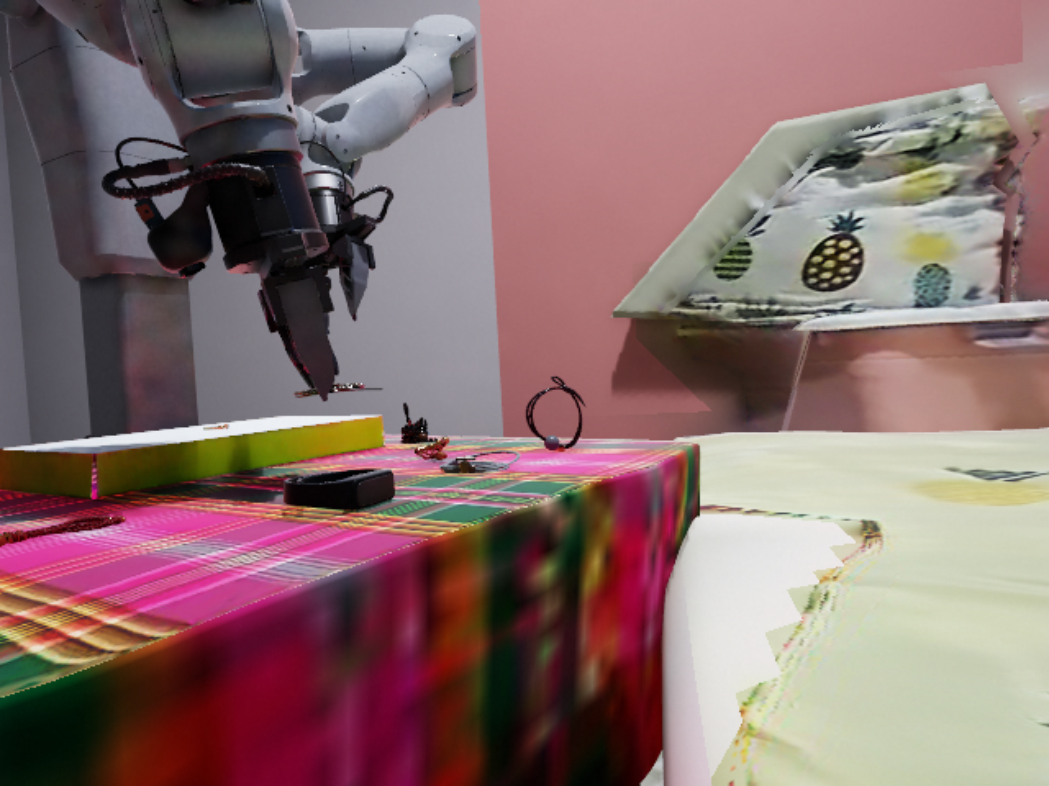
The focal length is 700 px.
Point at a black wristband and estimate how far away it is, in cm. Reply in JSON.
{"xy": [372, 487], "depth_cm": 40.3}
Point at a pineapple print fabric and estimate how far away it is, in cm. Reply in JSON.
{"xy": [885, 233], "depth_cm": 124.1}
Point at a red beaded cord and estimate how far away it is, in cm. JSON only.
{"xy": [105, 521], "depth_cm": 39.1}
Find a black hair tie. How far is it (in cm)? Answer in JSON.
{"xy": [553, 442], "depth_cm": 60.2}
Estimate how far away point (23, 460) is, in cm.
53.9
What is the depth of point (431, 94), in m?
1.012
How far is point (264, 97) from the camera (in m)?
1.049
